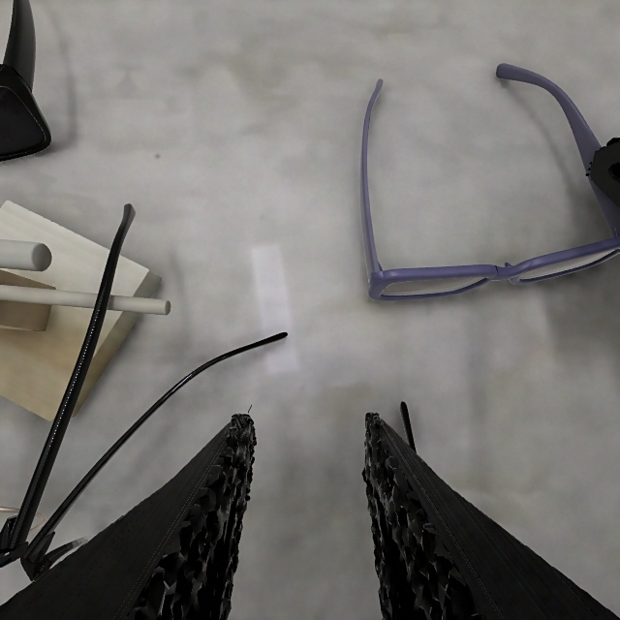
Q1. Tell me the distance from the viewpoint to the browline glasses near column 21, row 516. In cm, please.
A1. about 10.1 cm

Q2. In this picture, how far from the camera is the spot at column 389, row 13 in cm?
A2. about 23.8 cm

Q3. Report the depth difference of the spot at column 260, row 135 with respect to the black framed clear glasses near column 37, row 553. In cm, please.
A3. about 8.3 cm

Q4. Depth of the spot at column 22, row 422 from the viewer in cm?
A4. about 18.7 cm

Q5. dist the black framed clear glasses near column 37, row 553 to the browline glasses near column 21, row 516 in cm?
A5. about 5.6 cm

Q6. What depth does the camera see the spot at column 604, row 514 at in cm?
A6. about 18.4 cm

